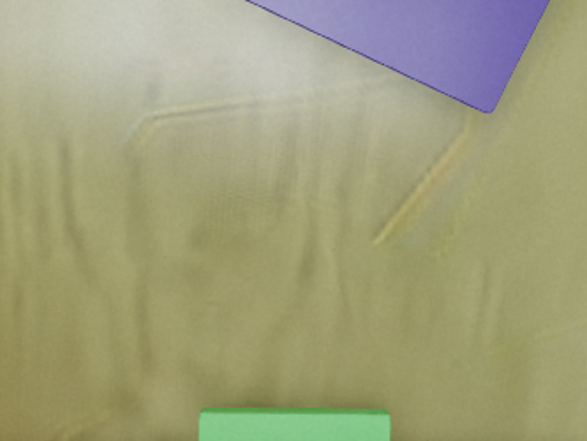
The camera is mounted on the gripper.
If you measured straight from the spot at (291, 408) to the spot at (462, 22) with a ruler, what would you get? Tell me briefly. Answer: Best guess: 9.0 cm.
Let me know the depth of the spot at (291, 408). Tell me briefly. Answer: Maybe 16.0 cm.
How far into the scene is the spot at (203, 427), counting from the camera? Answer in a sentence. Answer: The spot at (203, 427) sits about 15.9 cm away.
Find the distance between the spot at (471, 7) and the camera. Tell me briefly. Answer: About 14.1 cm from the camera.
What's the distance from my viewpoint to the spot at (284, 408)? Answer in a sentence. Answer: I'd say 16.0 cm.
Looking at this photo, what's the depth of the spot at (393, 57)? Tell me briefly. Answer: Roughly 14.3 cm.
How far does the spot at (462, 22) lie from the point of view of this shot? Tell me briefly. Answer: About 14.1 cm from the camera.
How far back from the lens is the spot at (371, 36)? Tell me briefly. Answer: 14.2 cm or so.
